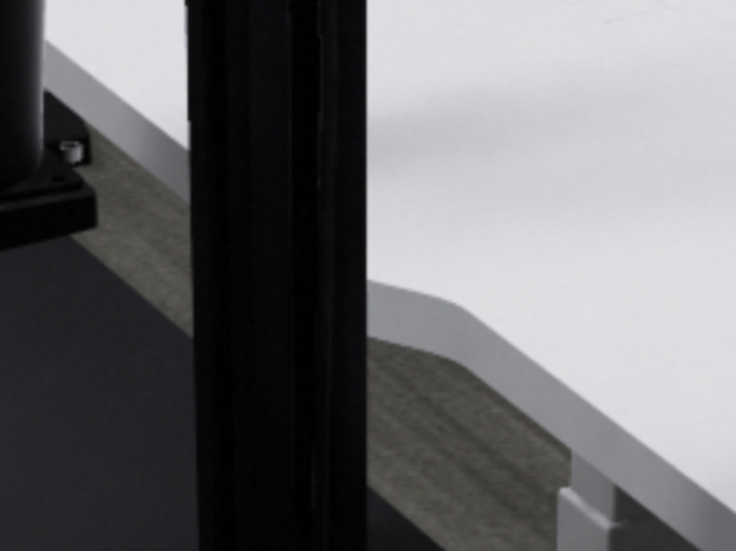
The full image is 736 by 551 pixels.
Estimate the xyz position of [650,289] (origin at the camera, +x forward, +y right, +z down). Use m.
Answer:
(1.374, 0.106, 0.005)

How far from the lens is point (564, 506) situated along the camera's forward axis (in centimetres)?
190.6

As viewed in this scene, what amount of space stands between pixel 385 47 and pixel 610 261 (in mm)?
228

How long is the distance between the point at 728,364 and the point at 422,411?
60.94 inches

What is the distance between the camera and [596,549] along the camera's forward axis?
188.7 cm

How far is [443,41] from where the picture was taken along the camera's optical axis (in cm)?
159.2

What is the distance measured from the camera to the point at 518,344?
1.333 meters

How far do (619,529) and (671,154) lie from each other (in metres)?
0.429

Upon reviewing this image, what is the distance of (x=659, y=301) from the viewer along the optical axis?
136.5 cm

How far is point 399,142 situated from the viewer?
1.495 metres

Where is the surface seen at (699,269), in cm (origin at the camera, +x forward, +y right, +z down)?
(138.9, 12.5, -0.2)

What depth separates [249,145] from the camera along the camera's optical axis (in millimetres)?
1051

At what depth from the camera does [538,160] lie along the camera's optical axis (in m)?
1.480

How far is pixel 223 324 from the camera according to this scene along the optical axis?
1108mm

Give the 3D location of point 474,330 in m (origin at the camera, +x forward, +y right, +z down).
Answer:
(1.358, 0.039, 0.020)

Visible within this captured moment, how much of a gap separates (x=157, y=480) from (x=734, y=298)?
265mm
